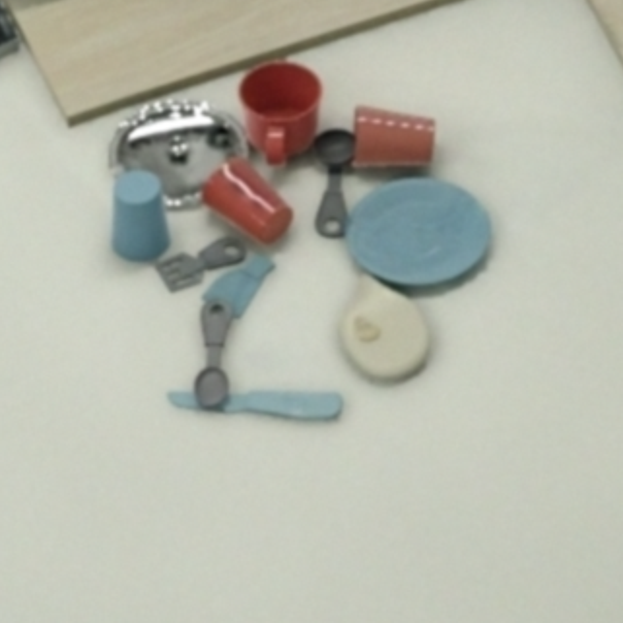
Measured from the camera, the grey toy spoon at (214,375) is 3.3 m away.
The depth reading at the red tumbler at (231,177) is 3.3 m.
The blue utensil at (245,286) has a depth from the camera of 3.3 m.
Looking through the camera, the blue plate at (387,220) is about 3.4 m away.
